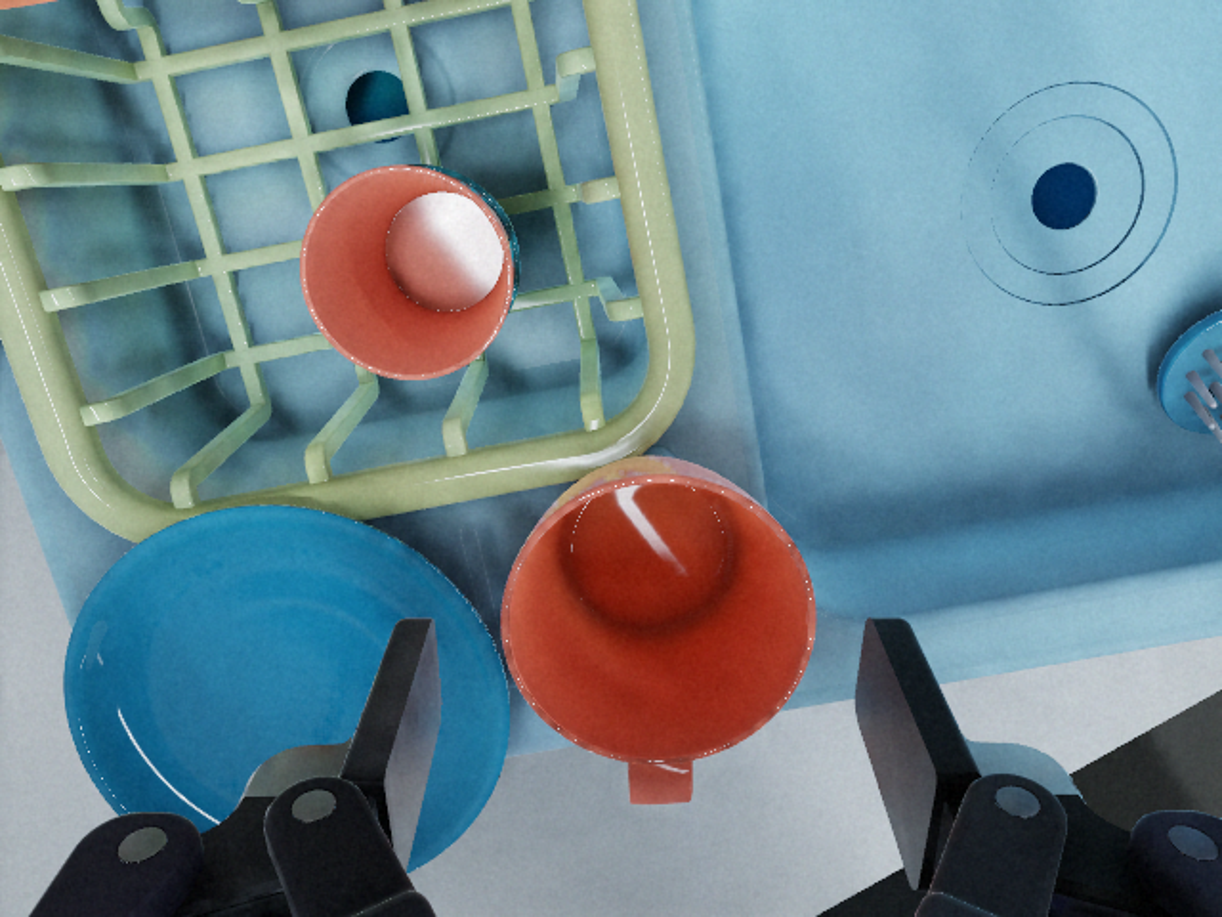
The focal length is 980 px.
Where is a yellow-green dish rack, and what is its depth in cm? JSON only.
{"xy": [619, 39], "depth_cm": 18.7}
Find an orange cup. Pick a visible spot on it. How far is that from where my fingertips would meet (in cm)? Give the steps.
Where the fingertips would meet: at (648, 639), depth ≈ 17.1 cm
Orange cup: at (380, 283), depth ≈ 22.8 cm
Ahead = object depth - fingertip depth = 22.8 - 17.1 = 5.7 cm
Right of the fingertips ≈ -6.0 cm
Down from the fingertips ≈ -7.2 cm
Distance = sqrt(ahead^2 + right^2 + down^2) = sqrt(5.7^2 + (-6.0)^2 + (-7.2)^2) = 11.0 cm
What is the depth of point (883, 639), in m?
0.15
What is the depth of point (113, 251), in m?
0.24
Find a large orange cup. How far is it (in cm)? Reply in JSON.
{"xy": [673, 585], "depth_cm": 22.0}
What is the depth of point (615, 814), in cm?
35.9
